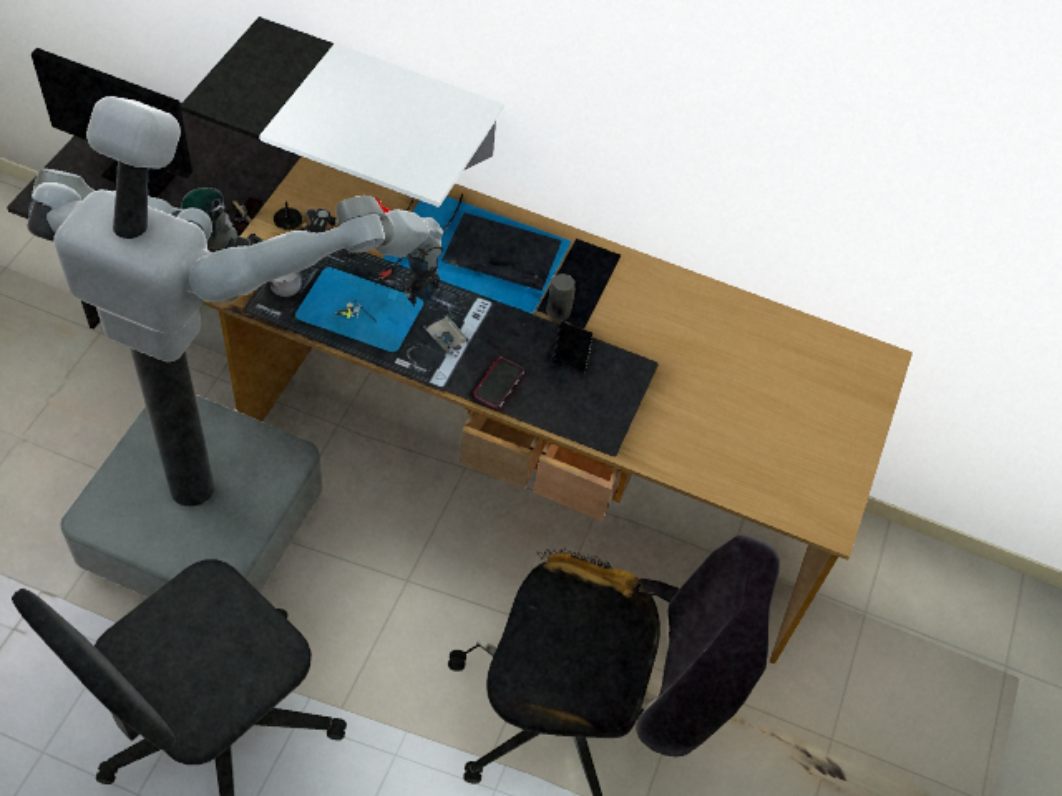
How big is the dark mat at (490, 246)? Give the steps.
True size ≈ 29.7 cm
Endpoints: (453, 236), (552, 265)
Apparent size = √((552 - 453)² + (265 - 236)²) = 103 px
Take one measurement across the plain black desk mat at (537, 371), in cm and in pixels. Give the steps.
True size ≈ 47.8 cm
Endpoints: (471, 345), (636, 410)
Apparent size = √((636 - 471)² + (410 - 345)²) = 177 px
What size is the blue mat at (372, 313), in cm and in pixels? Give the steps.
True size ≈ 30.0 cm
Endpoints: (310, 291), (411, 327)
Apparent size = √((411 - 310)² + (327 - 291)²) = 107 px
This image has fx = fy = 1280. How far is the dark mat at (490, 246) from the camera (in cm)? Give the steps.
Depth = focal length × true size / apparent size = 1280 × 29.7 / 103 = 369.1 cm
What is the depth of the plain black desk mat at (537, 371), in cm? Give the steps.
Depth = focal length × true size / apparent size = 1280 × 47.8 / 177 = 345.7 cm
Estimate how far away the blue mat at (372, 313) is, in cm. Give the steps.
Depth = focal length × true size / apparent size = 1280 × 30.0 / 107 = 358.9 cm
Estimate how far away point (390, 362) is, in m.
3.391
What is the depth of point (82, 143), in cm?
387.4
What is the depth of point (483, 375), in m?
3.390
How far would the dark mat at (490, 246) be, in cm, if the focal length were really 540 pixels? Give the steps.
Depth = focal length × true size / apparent size = 540 × 29.7 / 103 = 155.7 cm
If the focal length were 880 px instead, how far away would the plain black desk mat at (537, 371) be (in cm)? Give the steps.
Depth = focal length × true size / apparent size = 880 × 47.8 / 177 = 237.6 cm
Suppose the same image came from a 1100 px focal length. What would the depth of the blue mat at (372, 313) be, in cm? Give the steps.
Depth = focal length × true size / apparent size = 1100 × 30.0 / 107 = 308.4 cm
